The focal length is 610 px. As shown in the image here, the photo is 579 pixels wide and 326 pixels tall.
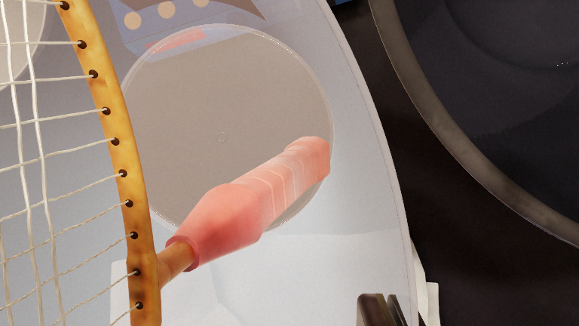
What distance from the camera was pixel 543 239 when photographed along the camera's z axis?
49.0cm

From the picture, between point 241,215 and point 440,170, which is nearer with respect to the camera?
point 241,215

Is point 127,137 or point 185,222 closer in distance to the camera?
point 127,137

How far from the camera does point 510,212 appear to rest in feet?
1.601

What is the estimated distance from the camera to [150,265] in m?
0.173

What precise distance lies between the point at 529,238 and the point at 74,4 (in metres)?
0.437

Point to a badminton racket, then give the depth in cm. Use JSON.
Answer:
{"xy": [247, 204], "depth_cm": 23.6}

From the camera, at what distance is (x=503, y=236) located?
493mm

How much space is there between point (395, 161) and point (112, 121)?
357mm

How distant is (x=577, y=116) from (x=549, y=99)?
0.030 meters

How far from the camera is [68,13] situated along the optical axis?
0.142 metres

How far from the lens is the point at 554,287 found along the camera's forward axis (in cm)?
49.7

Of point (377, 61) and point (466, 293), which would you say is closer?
point (377, 61)

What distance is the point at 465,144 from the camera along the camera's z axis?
21.0 centimetres

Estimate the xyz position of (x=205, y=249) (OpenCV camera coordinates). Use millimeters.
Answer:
(-28, 29, 205)

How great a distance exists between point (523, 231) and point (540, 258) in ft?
0.089

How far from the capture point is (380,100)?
48.1 cm

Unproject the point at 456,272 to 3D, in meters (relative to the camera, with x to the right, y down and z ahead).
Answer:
(0.138, 0.090, 0.504)
